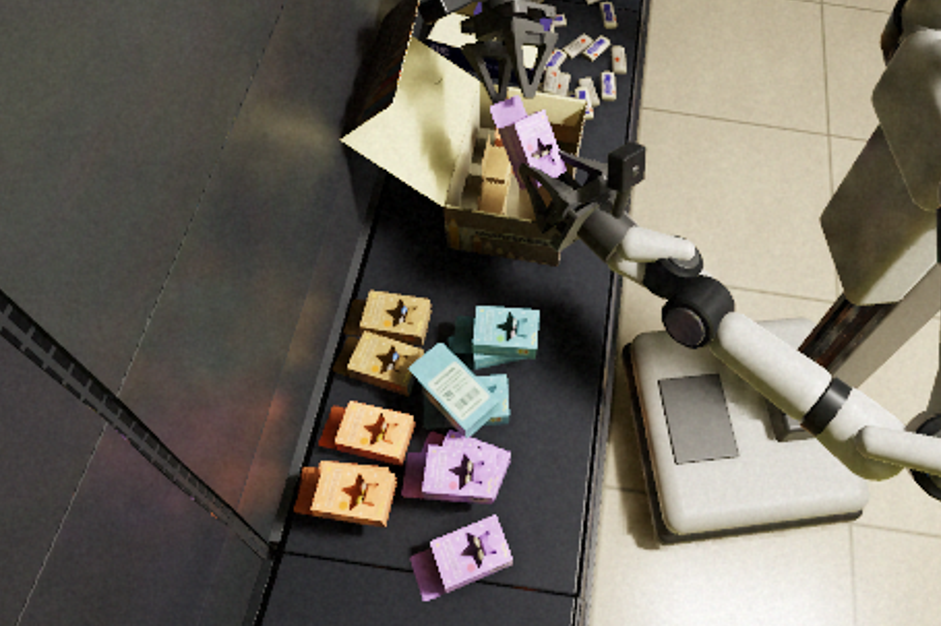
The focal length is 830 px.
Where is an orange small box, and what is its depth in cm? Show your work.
Pixel: (331, 501)
Opposite edges: (341, 520), (350, 466)
Apparent size = sqrt((350 - 341)^2 + (520 - 466)^2) = 55 px
Physical size ≈ 5.5 cm
Distance from the camera = focal length * physical size / apparent size = 830 * 5.5 / 55 = 83.0 cm
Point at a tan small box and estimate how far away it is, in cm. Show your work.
Pixel: (381, 360)
Opposite edges: (371, 383), (386, 336)
Apparent size = sqrt((386 - 371)^2 + (383 - 336)^2) = 49 px
Physical size ≈ 5.9 cm
Distance from the camera = focal length * physical size / apparent size = 830 * 5.9 / 49 = 99.9 cm
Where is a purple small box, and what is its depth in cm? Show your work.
Pixel: (530, 145)
Opposite edges: (505, 148), (552, 130)
Apparent size = sqrt((552 - 505)^2 + (148 - 130)^2) = 50 px
Physical size ≈ 5.9 cm
Distance from the camera = focal length * physical size / apparent size = 830 * 5.9 / 50 = 97.9 cm
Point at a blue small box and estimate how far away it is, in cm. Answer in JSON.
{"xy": [518, 339], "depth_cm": 98.7}
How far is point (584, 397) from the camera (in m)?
1.022
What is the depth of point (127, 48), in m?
0.488
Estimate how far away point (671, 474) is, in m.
1.836
